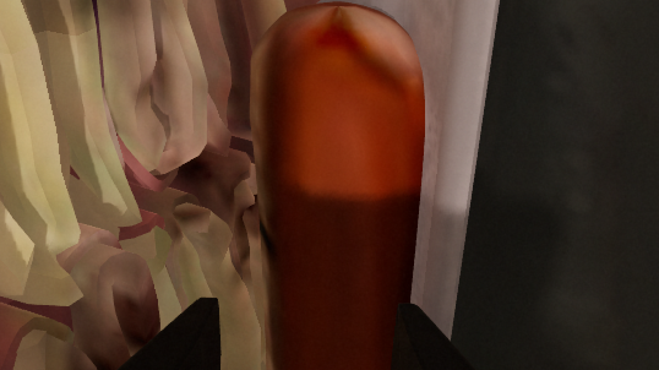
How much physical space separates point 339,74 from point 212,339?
1.70 inches

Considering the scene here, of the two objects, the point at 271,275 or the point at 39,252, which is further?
the point at 271,275

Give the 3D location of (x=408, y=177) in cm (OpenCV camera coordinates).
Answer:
(1.2, -0.1, 11.2)

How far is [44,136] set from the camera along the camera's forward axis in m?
0.084

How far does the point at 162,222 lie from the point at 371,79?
3.8cm

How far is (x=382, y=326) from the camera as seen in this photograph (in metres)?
0.128

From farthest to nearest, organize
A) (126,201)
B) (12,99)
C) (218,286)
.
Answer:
(218,286) > (126,201) > (12,99)

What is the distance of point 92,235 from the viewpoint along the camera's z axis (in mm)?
93

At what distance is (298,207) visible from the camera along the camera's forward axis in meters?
0.118

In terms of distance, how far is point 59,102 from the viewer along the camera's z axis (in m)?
0.099

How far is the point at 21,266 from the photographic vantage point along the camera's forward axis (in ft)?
0.272

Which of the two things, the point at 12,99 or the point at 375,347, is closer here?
the point at 12,99

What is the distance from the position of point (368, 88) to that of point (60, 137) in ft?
0.139

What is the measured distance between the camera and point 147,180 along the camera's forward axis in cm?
10.9

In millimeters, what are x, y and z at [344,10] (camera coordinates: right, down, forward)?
(2, -26, 111)

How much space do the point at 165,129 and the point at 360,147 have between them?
0.030 m

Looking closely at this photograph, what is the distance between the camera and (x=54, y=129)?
3.35 inches
